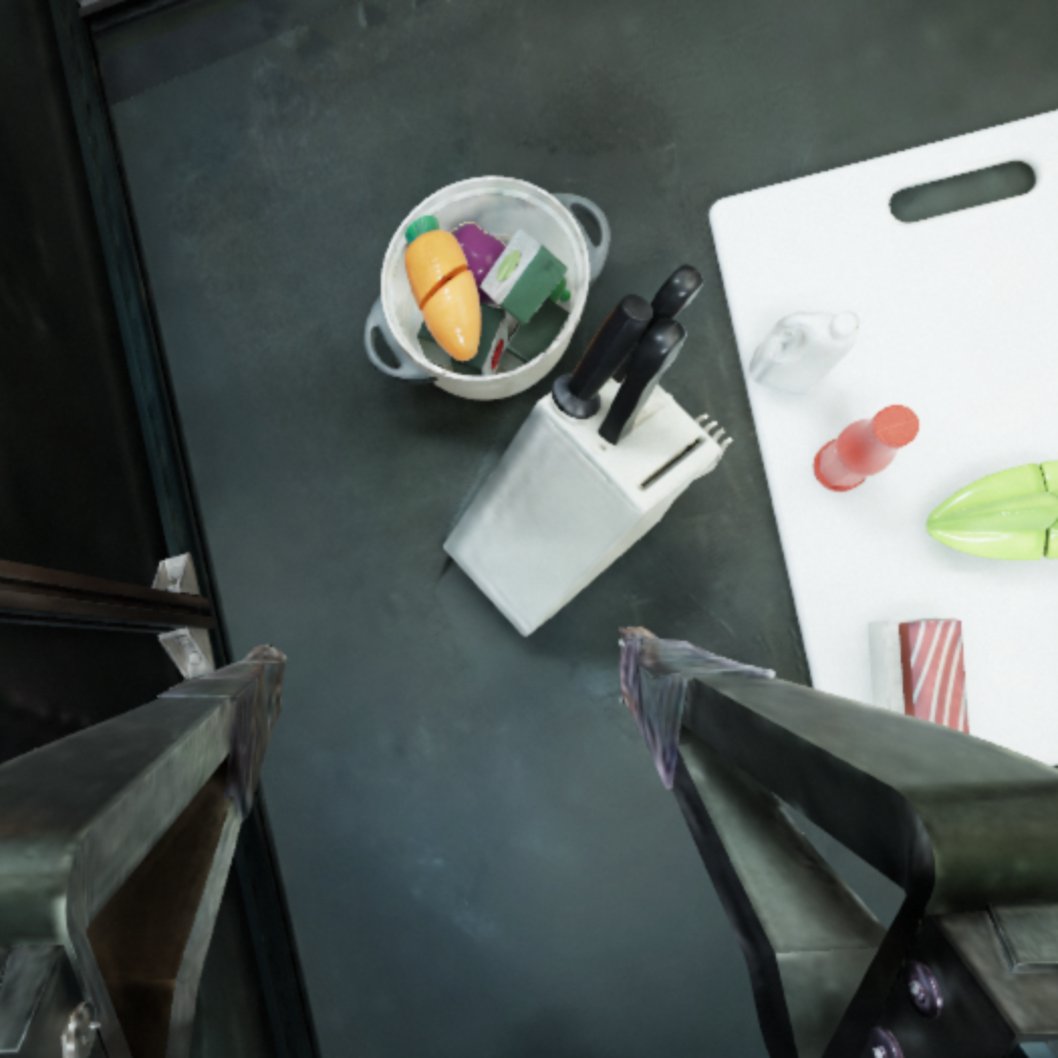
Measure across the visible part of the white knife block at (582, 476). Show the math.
True span ≈ 14.6 cm
Edge pixels: (473, 581), (669, 393)
Span in pixels = sqrt((669 - 473)^2 + (581 - 393)^2) = 272 px
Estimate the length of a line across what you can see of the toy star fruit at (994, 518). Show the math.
True span ≈ 4.4 cm
Edge pixels: (994, 474), (994, 558)
Span in pixels = 558 - 474 = 84 px
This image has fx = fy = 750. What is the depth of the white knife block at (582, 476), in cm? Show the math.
Depth = focal length * true span / span in pixels = 750 * 14.6 / 272 = 40.3 cm
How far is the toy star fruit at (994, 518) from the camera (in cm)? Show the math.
Depth = focal length * true span / span in pixels = 750 * 4.4 / 84 = 39.3 cm
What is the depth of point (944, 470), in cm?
42.8
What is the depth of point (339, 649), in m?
0.484
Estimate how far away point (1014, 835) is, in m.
0.073
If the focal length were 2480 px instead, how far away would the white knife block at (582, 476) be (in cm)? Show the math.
Depth = focal length * true span / span in pixels = 2480 * 14.6 / 272 = 133.1 cm
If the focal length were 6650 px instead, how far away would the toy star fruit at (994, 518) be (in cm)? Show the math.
Depth = focal length * true span / span in pixels = 6650 * 4.4 / 84 = 348.3 cm
